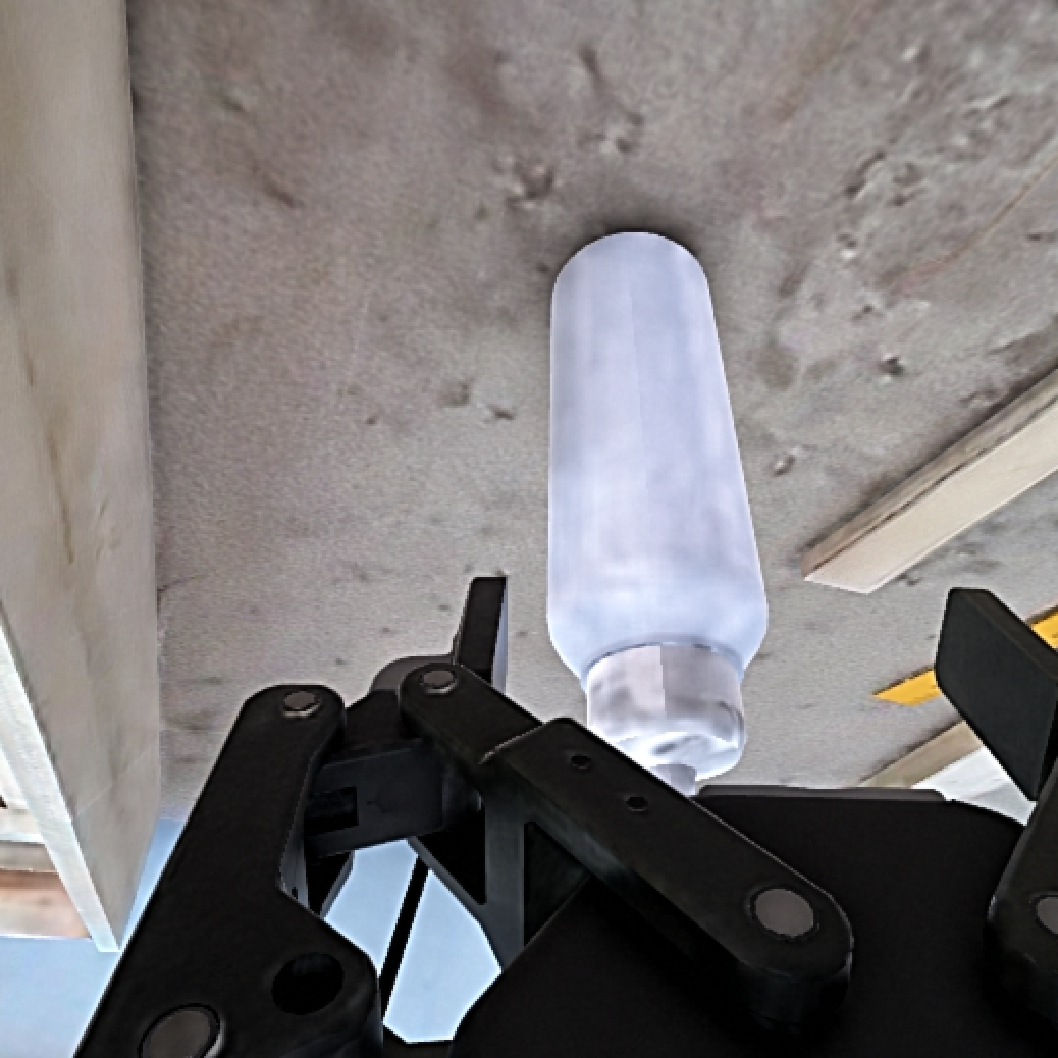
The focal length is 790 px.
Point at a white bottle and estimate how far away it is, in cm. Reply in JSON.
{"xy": [675, 445], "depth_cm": 20.1}
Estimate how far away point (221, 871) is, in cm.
7.9
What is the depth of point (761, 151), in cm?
24.3
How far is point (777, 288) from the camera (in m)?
0.284
